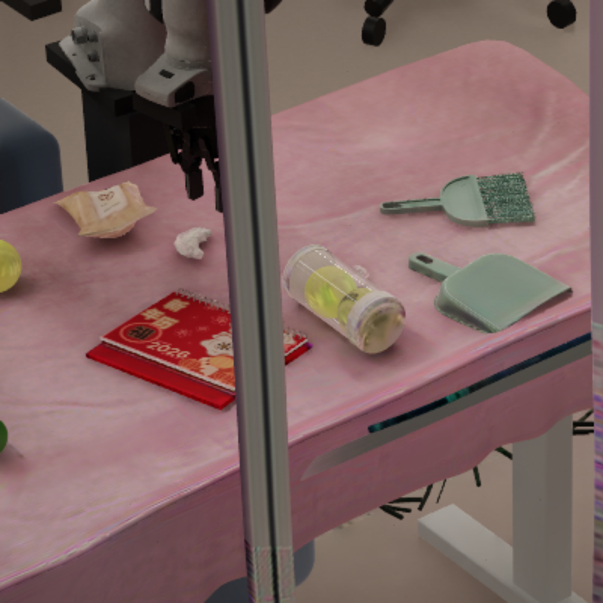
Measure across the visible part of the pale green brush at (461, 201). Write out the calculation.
Actual span ≈ 19.4 cm
Edges: (380, 208), (528, 197)
Span in pixels = √((528 - 380)² + (208 - 197)²) = 148 px
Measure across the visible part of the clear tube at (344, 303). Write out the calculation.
Actual span ≈ 7.1 cm
Edges: (330, 325), (363, 277)
Span in pixels = √((363 - 330)² + (325 - 277)²) = 58 px
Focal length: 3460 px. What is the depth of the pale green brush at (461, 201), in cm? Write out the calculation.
Depth = focal length · actual span / span in pixels = 3460 · 19.4 / 148 = 453.5 cm
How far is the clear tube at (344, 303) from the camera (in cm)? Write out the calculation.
Depth = focal length · actual span / span in pixels = 3460 · 7.1 / 58 = 423.6 cm
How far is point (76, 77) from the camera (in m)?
4.80
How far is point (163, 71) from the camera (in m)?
4.26
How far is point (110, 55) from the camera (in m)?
4.73
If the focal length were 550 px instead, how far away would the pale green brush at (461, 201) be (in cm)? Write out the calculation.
Depth = focal length · actual span / span in pixels = 550 · 19.4 / 148 = 72.1 cm
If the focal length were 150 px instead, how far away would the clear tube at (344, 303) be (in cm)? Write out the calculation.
Depth = focal length · actual span / span in pixels = 150 · 7.1 / 58 = 18.4 cm
